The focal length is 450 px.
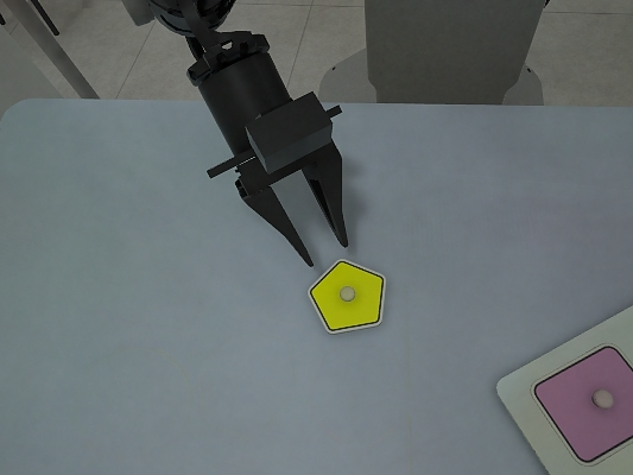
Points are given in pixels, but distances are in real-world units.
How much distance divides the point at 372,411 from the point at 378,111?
0.30 metres

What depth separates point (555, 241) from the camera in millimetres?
388

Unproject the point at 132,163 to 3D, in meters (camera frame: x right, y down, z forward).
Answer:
(-0.196, -0.079, 0.490)

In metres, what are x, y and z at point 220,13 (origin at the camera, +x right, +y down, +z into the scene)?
(-0.065, -0.151, 0.310)

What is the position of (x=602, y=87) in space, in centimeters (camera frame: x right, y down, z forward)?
(87.6, -46.0, 136.8)

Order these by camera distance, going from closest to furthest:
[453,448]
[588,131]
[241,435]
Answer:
[453,448], [241,435], [588,131]

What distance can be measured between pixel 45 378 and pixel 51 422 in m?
0.04

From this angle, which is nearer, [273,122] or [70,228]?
[273,122]

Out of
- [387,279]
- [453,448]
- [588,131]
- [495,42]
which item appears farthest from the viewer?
[495,42]

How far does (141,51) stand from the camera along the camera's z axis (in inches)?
67.29

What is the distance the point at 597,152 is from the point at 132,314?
1.493ft

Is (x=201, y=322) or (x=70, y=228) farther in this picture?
(x=70, y=228)

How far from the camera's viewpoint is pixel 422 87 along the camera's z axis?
0.57 m

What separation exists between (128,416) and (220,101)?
0.26m

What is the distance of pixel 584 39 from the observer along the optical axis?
1.46 metres

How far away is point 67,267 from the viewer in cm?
44.0

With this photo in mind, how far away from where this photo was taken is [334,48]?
1.59 m

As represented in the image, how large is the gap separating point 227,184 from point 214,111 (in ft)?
0.48

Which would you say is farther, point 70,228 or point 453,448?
point 70,228

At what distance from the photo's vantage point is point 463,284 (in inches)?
15.04

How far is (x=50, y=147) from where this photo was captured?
0.52m

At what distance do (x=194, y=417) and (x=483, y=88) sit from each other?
487 mm

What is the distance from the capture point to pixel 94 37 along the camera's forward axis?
178.2cm
